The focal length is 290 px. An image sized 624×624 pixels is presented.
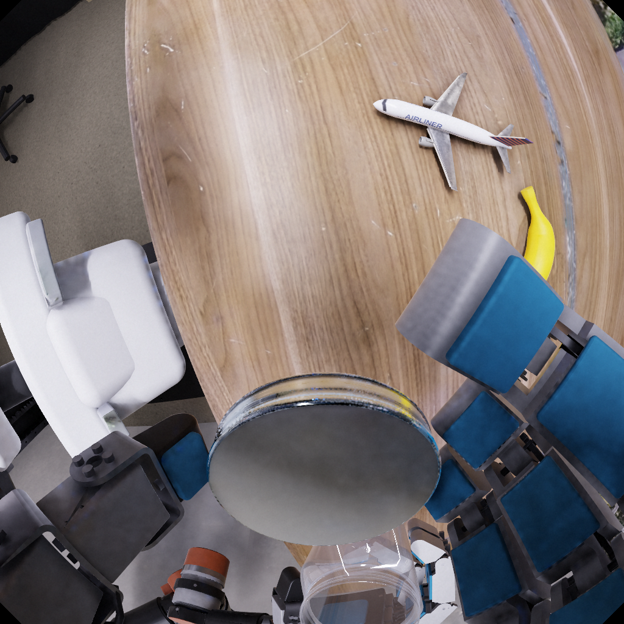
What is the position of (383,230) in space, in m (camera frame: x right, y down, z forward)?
(0.065, -0.074, 0.255)

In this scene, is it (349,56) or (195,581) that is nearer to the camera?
(349,56)

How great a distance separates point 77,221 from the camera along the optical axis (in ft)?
3.421

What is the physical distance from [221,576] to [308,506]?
39.8 centimetres

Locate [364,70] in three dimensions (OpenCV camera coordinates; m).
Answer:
(0.049, -0.226, 0.207)

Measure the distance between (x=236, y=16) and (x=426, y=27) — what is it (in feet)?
0.641

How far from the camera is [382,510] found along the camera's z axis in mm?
92

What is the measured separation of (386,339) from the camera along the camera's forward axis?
11.32 inches

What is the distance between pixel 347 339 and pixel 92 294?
0.431 metres

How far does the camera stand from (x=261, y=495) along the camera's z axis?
0.295ft

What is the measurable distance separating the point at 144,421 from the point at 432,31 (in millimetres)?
1824

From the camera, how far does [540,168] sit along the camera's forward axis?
9.06 inches

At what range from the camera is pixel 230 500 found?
92mm

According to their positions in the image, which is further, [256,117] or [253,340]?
[253,340]

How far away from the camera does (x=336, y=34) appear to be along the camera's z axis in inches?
7.61

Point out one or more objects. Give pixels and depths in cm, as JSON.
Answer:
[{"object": "banana", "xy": [545, 245], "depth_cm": 23.0}, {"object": "toy airplane", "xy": [440, 123], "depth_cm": 20.4}]

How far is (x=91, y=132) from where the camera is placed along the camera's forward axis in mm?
915

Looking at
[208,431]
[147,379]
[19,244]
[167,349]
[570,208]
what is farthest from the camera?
[208,431]
